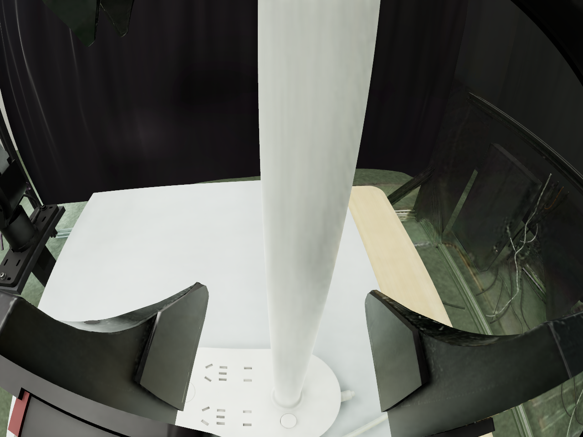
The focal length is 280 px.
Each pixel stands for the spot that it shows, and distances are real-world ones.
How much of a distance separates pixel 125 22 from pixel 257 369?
429 millimetres

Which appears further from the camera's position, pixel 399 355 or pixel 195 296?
pixel 195 296

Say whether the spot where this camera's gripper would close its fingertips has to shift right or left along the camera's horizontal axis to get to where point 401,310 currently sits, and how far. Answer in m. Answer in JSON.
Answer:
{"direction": "right", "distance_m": 0.048}

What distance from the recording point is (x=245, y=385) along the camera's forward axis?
0.221 metres

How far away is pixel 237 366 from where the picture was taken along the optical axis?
23.5cm

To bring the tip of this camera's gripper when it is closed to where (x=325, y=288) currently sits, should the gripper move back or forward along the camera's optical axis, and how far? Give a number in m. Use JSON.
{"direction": "back", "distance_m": 0.057}

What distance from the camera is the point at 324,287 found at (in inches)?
3.21

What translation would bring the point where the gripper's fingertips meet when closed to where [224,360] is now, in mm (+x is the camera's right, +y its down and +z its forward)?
(-61, 100, 99)

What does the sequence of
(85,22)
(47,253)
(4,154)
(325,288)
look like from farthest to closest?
(47,253)
(4,154)
(85,22)
(325,288)

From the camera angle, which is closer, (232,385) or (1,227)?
(232,385)

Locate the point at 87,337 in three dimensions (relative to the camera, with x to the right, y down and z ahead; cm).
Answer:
(-5.0, 2.9, 5.1)

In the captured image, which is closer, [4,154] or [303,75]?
[303,75]

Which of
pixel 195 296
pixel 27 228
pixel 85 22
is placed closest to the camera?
pixel 195 296

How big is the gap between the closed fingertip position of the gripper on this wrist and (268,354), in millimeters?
144

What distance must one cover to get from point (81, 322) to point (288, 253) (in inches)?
2.68

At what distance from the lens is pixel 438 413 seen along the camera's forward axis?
63 millimetres

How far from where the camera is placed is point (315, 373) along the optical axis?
0.233 meters

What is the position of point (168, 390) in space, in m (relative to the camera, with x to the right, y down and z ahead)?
(-0.048, 0.068, 0.089)

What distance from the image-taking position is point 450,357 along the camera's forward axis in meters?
0.063

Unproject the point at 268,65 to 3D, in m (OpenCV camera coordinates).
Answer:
(-0.004, -0.025, 0.041)

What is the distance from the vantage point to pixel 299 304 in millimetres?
82

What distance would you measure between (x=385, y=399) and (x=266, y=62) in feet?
0.423

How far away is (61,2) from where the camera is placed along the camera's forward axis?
0.141 meters

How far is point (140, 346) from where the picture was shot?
77 mm

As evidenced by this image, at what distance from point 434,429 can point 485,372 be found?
3.5 cm
